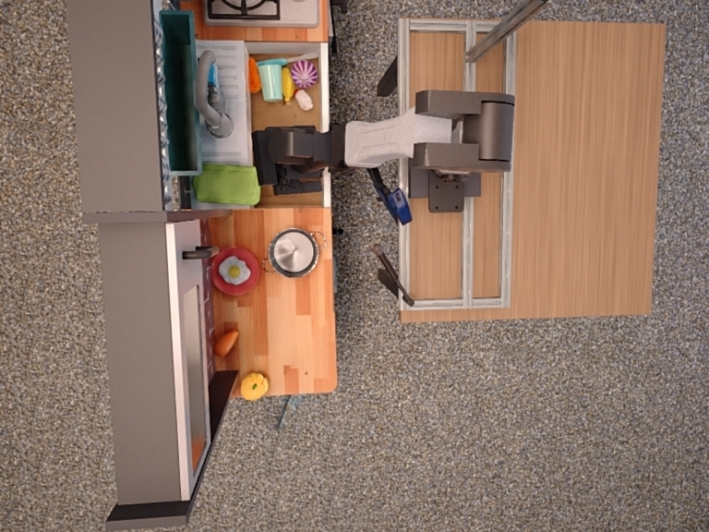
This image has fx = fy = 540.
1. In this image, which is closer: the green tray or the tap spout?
The tap spout is in front.
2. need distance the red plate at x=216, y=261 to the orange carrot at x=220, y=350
Best guess: 175 mm.
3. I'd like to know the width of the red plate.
I'd say 95 mm.
